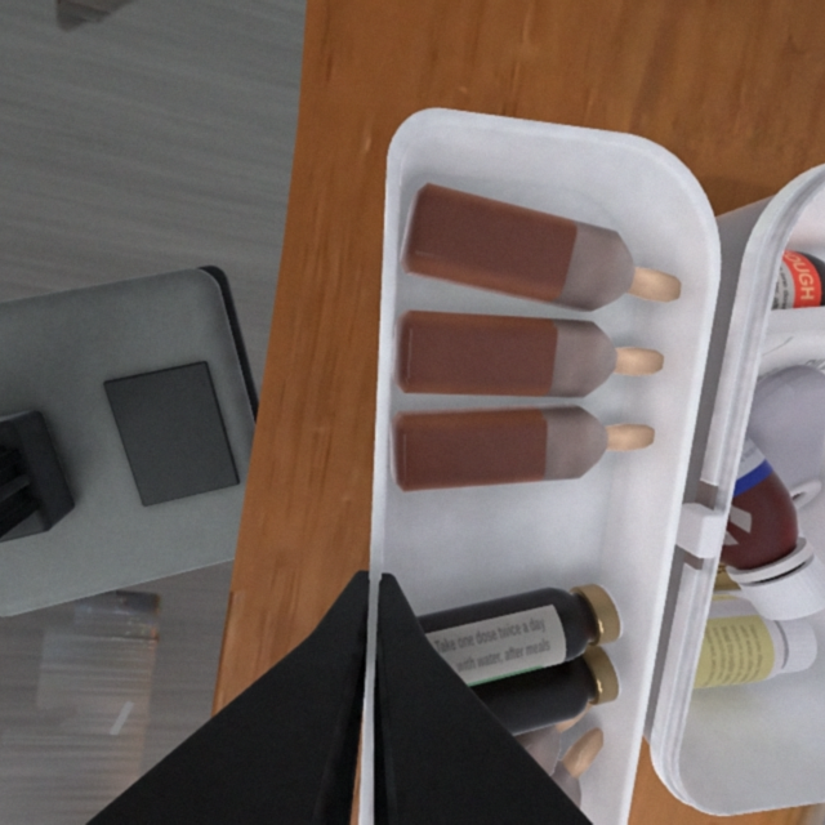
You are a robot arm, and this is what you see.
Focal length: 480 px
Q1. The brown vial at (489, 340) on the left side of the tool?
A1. No

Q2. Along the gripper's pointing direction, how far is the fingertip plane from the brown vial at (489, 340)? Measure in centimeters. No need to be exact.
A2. 1 cm

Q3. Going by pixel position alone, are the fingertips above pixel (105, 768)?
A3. Yes

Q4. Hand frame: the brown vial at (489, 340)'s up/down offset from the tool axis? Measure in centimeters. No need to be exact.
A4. Up 6 cm

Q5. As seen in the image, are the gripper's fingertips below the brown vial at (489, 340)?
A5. Yes

